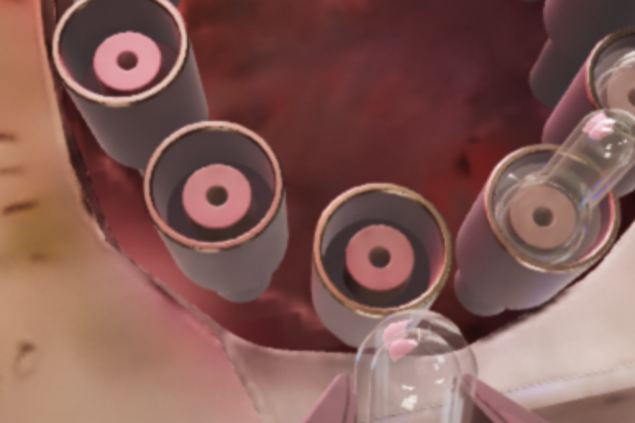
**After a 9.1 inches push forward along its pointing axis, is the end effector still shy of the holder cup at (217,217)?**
No

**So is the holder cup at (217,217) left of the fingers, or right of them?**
Aligning the TCP with the holder cup at (217,217) requires a shift to the left.

